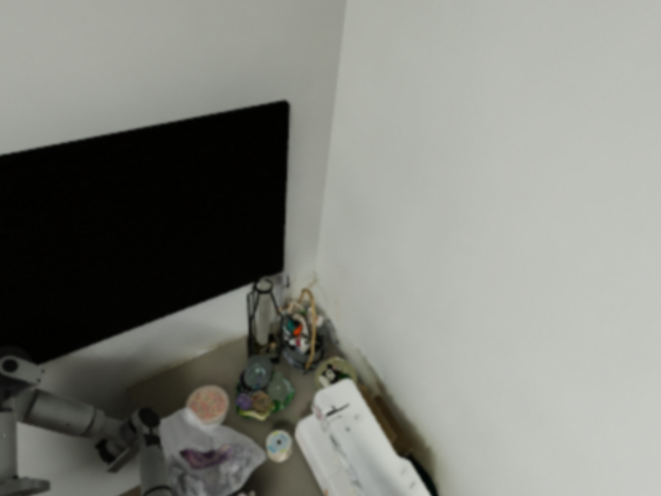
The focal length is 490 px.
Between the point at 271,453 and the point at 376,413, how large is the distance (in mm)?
290

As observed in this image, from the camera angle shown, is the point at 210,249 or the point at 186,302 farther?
the point at 186,302

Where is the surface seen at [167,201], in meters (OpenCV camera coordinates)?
(-0.320, -0.092, 1.029)

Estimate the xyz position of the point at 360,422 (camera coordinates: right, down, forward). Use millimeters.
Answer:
(71, 409, 1129)

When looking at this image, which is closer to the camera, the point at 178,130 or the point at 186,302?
the point at 178,130

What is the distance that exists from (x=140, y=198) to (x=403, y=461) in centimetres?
78.3

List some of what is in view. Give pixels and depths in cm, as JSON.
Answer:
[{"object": "dark basket", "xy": [299, 357], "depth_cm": 148.1}, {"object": "black metal frame container", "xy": [255, 344], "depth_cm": 149.3}]

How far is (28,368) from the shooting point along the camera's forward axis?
36.56 inches

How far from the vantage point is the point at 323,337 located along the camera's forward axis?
4.971 ft

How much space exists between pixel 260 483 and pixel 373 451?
380mm

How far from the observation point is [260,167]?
3.575 ft

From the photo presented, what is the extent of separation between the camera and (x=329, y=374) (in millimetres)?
1465

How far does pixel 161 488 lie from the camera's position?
3.309 ft

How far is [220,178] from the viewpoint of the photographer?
41.56 inches

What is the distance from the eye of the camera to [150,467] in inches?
40.68

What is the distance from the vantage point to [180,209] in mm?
1060

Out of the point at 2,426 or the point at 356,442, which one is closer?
the point at 2,426

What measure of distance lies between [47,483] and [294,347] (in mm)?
727
